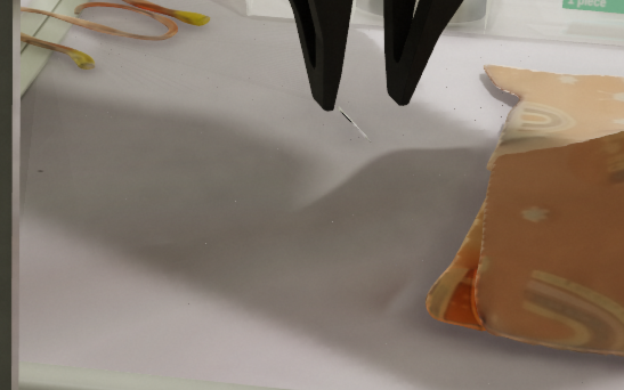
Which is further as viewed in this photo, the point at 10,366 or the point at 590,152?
the point at 590,152

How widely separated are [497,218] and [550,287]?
4.0 cm

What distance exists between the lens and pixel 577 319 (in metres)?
0.642

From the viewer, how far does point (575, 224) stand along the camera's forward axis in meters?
0.680

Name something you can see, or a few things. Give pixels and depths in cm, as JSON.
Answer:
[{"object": "curling peach fabric strip", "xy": [152, 7], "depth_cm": 90.4}]

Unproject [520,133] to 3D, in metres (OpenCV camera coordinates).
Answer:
(0.074, -0.022, 0.777)

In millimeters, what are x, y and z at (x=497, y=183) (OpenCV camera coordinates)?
(60, -4, 715)

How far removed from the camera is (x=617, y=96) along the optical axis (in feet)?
2.720

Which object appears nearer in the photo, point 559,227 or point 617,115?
point 559,227

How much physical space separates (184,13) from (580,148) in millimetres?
229

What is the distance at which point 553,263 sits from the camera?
2.168ft

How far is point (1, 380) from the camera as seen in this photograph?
13.49 inches

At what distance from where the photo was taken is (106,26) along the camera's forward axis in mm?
878

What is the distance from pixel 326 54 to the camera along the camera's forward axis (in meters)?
0.765

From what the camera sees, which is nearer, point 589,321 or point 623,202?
point 589,321

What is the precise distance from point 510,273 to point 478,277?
0.011 meters

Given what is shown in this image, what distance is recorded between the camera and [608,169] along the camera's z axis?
706mm

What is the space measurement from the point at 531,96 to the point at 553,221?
14.8 centimetres
